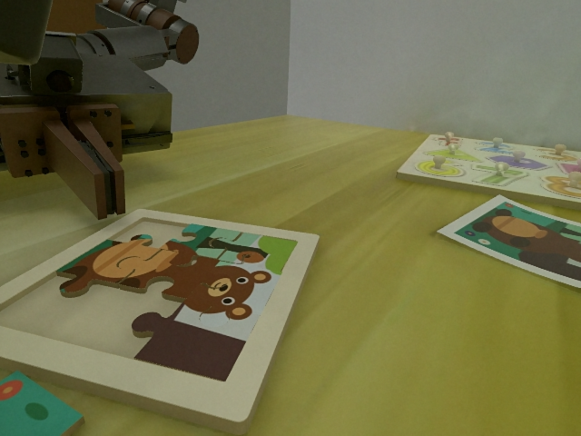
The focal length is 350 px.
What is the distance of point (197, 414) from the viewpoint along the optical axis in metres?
0.088

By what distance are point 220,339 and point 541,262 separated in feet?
0.530

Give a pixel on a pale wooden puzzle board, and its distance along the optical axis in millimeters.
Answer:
(76,327), 116 millimeters

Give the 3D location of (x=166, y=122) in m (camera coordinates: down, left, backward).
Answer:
(-0.070, 0.091, -0.255)

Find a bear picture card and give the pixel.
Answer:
(511, 233)

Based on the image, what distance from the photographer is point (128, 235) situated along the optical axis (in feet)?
0.582

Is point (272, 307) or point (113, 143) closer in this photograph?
point (272, 307)

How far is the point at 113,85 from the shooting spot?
22.9cm

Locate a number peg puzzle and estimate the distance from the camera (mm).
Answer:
(522, 192), 259 mm

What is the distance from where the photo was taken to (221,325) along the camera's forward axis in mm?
116

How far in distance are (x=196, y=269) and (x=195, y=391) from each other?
6.1 cm

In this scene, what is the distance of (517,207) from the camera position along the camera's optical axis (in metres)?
0.237

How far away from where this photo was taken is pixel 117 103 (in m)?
0.224

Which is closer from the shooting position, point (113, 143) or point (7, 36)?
point (7, 36)

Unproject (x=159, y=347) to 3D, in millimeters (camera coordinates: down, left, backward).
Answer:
(40, 40, -106)

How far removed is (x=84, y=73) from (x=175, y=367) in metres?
0.222

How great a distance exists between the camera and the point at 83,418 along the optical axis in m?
0.088

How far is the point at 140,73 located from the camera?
0.261 metres

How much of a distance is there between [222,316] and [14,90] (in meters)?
0.179

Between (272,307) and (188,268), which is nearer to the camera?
(272,307)
